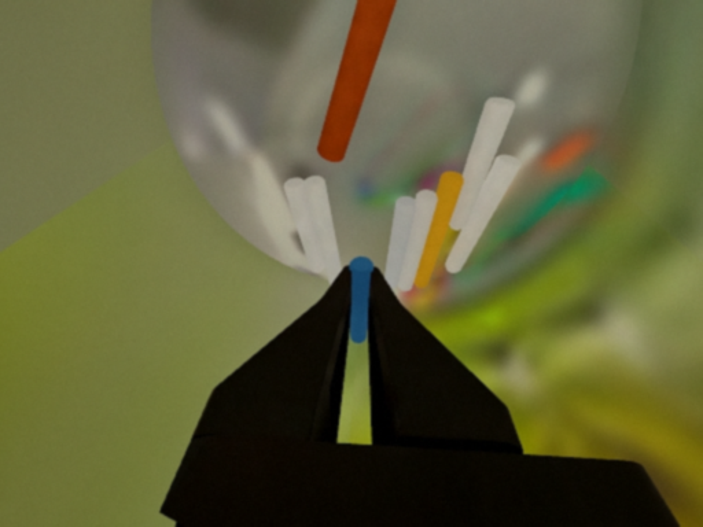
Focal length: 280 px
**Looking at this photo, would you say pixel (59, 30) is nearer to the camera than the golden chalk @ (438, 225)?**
yep

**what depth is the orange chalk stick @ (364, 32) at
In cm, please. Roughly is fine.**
8

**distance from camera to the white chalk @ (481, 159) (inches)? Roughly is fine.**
4

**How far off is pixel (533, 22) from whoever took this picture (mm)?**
85

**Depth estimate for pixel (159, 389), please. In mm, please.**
100

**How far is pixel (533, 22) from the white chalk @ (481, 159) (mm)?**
40

